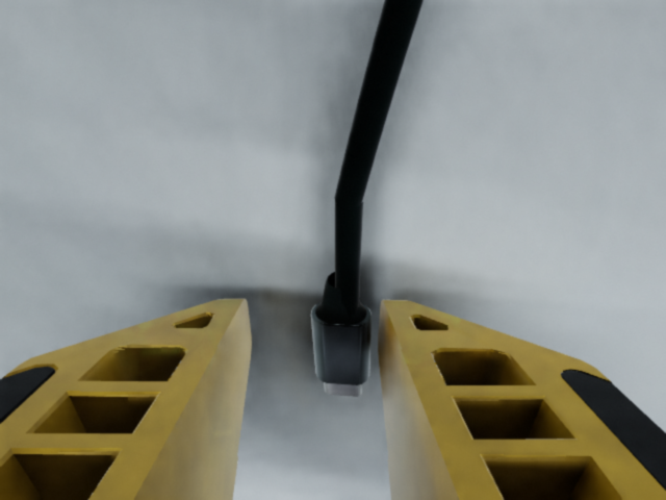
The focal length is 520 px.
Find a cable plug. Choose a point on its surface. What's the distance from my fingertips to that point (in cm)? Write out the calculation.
Where the fingertips would meet: at (311, 319), depth ≈ 9.9 cm
Cable plug: at (340, 367), depth ≈ 10.3 cm
Ahead = object depth - fingertip depth = 10.3 - 9.9 = 0.4 cm
Right of the fingertips ≈ 0.6 cm
Down from the fingertips ≈ 1.0 cm
Total distance = √(ahead² + right² + down²) = √(0.4² + 0.6² + 1.0²) = 1.2 cm
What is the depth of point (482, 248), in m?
0.092
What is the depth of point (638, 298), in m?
0.097
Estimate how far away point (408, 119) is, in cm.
7.8
